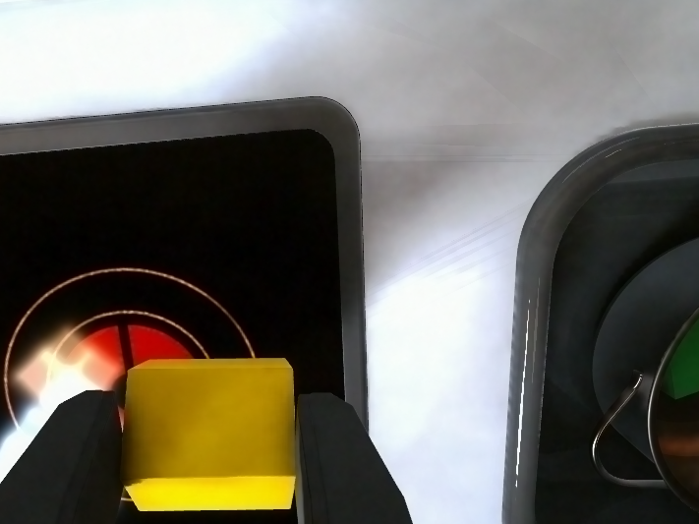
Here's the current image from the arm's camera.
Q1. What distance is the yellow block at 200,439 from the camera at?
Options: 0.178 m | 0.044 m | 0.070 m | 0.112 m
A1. 0.112 m

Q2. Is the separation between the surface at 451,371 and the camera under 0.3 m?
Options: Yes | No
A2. Yes

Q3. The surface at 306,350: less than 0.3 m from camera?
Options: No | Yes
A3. Yes

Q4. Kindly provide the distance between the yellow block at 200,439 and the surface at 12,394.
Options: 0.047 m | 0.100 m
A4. 0.100 m

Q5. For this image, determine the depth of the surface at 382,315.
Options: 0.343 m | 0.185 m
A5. 0.185 m

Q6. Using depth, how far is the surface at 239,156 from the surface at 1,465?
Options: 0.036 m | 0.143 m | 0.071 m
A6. 0.143 m

